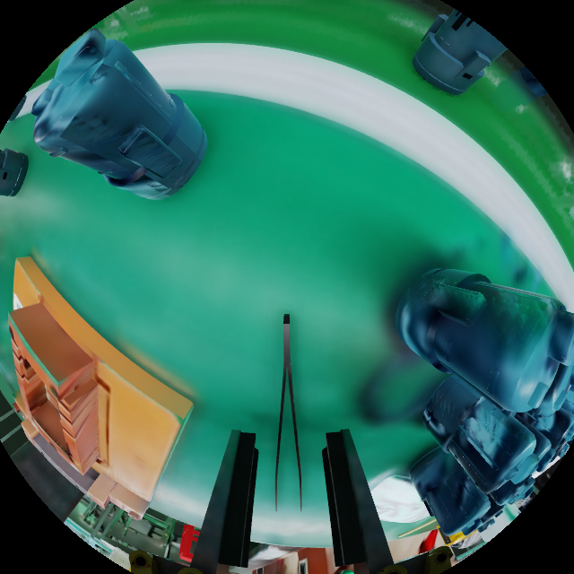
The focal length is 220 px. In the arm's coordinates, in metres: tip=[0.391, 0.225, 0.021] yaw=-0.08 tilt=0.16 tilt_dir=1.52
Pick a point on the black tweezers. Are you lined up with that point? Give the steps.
Black tweezers: pixel (287, 363)
Going straight down, the gripper lands at: (290, 426)
Offset right in the image ≈ -0.001 m
Offset up in the image ≈ 0.046 m
Image right, in the arm's axes = (cos(yaw), sin(yaw)) = (cos(-0.08), sin(-0.08)) = (0.997, -0.080)
Image up, in the arm's axes = (-sin(yaw), cos(yaw)) = (0.080, 0.997)
Move = offset right × image right + offset up × image up = -0.001 × (0.997, -0.080) + 0.046 × (0.080, 0.997) = (0.003, 0.046) m
Target = tip + move = (0.391, 0.225) + (0.003, 0.046) = (0.394, 0.271) m
Distance to move = √(0.003² + 0.046²) = 0.046 m
Lined up (within 0.02 m)? 0.046 ≥ 0.02, so no
